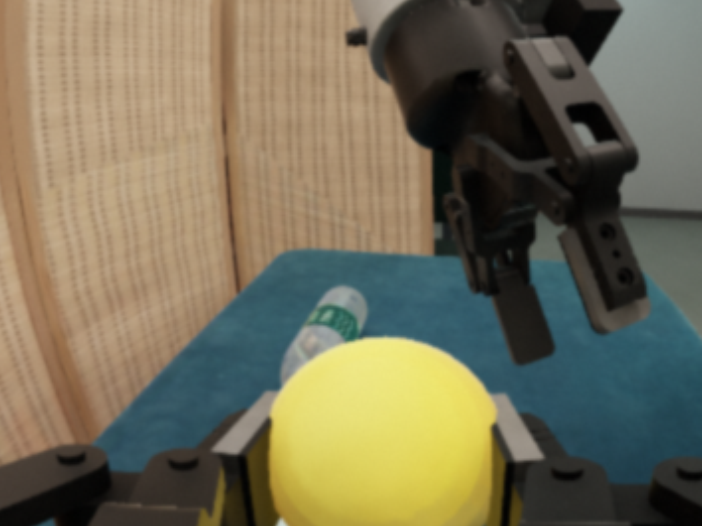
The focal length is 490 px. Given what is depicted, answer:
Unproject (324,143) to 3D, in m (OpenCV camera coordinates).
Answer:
(-0.062, -0.264, 1.062)

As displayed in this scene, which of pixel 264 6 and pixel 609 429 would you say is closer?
pixel 609 429

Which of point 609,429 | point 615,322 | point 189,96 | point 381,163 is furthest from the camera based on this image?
point 381,163

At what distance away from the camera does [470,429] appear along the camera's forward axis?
0.265 feet

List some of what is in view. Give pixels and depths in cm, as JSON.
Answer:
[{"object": "yellow ball", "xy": [348, 483], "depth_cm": 7.5}]

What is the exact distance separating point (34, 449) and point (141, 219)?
44.8 centimetres

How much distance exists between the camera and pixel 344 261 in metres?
0.91

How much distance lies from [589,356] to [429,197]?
658mm

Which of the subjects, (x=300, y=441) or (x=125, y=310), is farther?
(x=125, y=310)

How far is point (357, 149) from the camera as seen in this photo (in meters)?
1.08

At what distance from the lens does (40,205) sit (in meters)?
0.64

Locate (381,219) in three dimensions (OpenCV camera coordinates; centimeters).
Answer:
(7.3, -10.3, 114.7)

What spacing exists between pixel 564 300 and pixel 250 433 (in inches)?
28.33

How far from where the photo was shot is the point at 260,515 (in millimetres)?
79

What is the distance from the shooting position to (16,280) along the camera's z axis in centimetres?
60.4

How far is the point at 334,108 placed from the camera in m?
1.04

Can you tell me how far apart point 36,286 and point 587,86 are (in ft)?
2.50

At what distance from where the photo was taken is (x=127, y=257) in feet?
2.69
